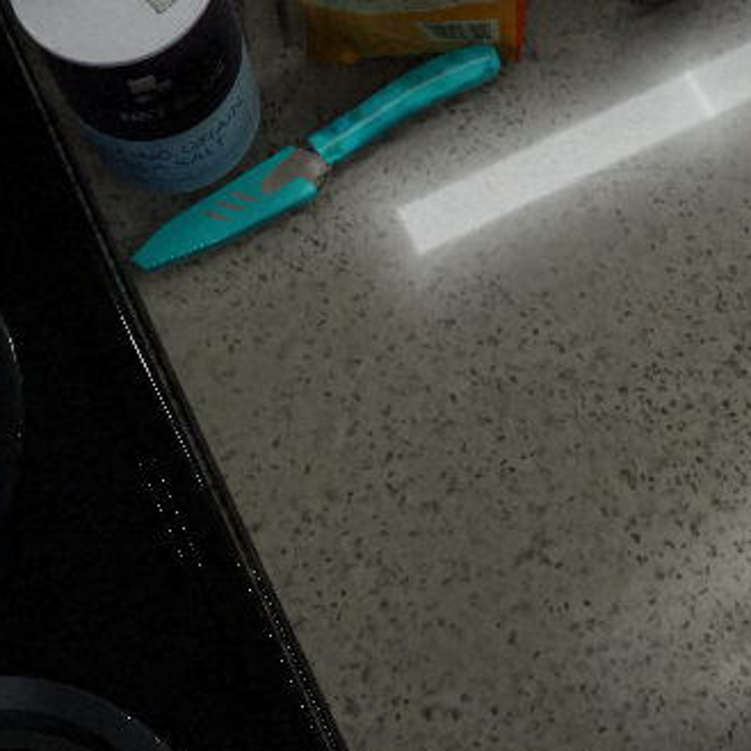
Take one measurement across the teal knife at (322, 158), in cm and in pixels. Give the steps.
Physical span ≈ 19.0 cm
Endpoints: (140, 271), (496, 52)
Span in pixels = √((496 - 140)² + (271 - 52)²) = 418 px
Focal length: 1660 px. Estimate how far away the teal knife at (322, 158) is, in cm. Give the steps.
Distance = focal length · physical span / span in pixels = 1660 · 19.0 / 418 = 75.5 cm
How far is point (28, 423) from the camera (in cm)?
71.4
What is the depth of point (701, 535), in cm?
69.3
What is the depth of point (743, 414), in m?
0.70
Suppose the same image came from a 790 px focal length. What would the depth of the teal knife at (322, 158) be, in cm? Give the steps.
Distance = focal length · physical span / span in pixels = 790 · 19.0 / 418 = 35.9 cm
